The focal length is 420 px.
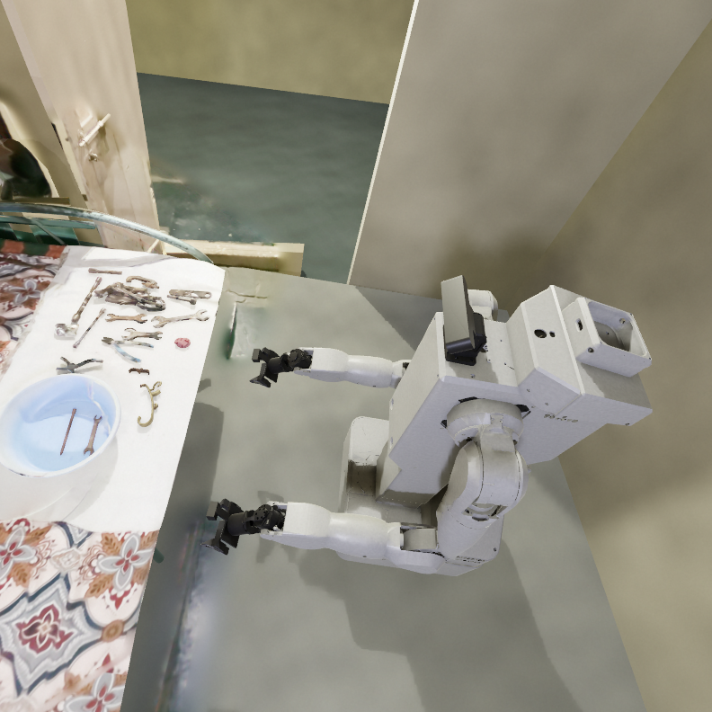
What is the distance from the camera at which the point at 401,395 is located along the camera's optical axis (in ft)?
3.770

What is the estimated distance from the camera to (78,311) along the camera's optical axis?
141.8cm

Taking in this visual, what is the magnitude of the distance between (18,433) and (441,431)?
3.830ft

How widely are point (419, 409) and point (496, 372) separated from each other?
185 millimetres

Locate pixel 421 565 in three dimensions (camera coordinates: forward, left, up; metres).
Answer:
(1.131, -0.167, -0.543)

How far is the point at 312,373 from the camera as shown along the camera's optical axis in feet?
4.691

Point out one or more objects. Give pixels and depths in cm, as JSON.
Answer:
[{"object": "light blue basin", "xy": [46, 424], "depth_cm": 119.2}]

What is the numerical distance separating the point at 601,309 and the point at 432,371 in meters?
0.348

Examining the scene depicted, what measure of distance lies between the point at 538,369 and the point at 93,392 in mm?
1217

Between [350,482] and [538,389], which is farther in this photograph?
[350,482]

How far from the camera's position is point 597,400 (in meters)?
0.788

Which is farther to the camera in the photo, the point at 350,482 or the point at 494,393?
the point at 350,482

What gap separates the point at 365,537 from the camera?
44.18 inches

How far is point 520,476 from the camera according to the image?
831 mm

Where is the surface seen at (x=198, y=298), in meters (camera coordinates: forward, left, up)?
(1.568, 0.601, 0.221)

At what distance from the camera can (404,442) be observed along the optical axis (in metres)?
1.094

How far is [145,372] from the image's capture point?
1.351 meters

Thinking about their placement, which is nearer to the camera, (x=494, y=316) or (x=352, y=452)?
(x=494, y=316)
